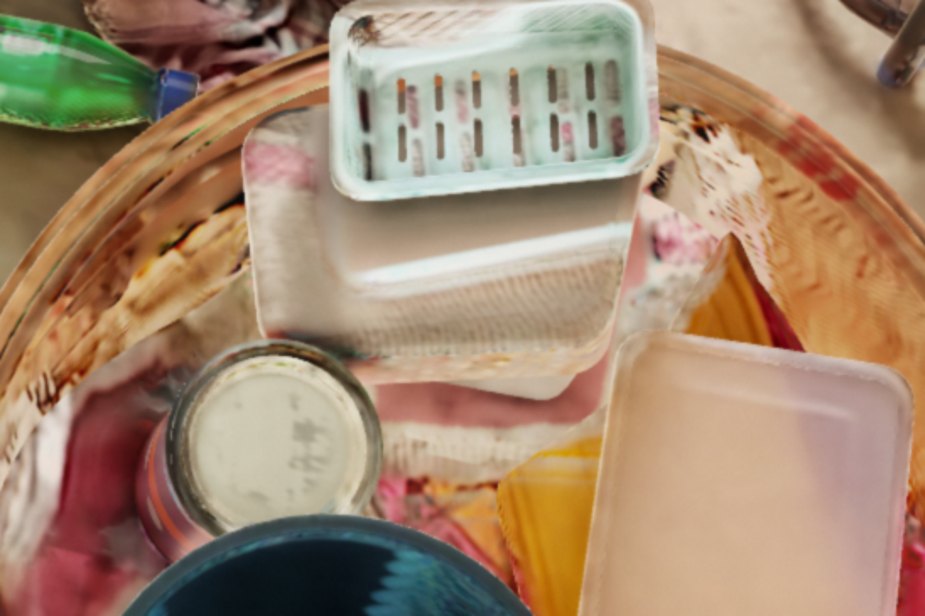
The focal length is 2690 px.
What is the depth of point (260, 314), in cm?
115.3
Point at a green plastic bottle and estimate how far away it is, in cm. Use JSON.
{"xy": [24, 73], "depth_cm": 134.4}
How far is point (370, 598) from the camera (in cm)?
111.2
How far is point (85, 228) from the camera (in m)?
1.190
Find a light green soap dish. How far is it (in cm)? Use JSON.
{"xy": [481, 39], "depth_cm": 118.4}
